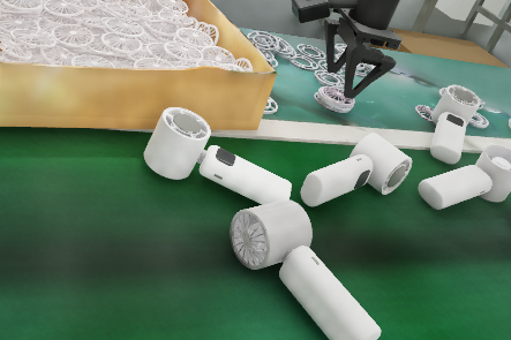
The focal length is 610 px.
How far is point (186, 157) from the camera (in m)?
0.616
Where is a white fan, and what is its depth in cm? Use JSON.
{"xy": [318, 294], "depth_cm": 50.3}
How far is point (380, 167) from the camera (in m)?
0.710
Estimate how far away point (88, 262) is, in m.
0.503
